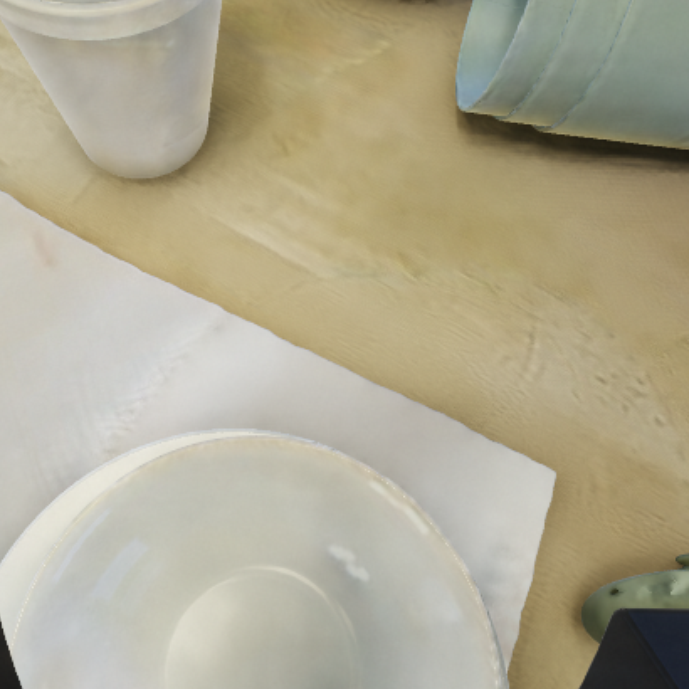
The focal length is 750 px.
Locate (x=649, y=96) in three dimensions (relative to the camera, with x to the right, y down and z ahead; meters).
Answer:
(0.111, -0.091, 0.286)

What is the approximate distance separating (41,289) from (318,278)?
0.11 meters

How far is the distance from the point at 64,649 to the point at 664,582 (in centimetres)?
18.5

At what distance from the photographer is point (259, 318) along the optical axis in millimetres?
296

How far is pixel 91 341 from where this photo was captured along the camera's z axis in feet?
0.92

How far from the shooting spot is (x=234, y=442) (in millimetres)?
228

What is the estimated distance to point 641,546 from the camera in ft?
0.93

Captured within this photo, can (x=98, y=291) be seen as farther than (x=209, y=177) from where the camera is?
No

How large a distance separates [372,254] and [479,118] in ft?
0.28

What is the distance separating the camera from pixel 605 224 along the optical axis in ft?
1.08

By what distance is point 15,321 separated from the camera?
281 millimetres

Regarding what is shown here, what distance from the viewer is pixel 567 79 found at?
0.28 m

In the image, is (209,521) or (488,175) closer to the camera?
(209,521)

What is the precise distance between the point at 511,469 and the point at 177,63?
187 mm

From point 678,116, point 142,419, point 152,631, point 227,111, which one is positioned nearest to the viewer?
point 152,631

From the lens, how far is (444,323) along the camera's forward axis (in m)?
0.30

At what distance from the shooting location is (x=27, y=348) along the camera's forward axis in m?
0.28

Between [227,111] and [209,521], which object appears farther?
[227,111]

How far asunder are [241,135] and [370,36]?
8.2 centimetres

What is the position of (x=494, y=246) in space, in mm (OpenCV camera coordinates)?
(62, -41, 319)

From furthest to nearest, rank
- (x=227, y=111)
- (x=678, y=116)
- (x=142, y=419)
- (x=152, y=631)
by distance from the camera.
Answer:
(x=227, y=111), (x=678, y=116), (x=142, y=419), (x=152, y=631)

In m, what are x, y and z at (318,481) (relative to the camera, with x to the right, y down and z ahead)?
(-0.009, 0.044, 0.240)

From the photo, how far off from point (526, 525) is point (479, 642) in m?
0.07
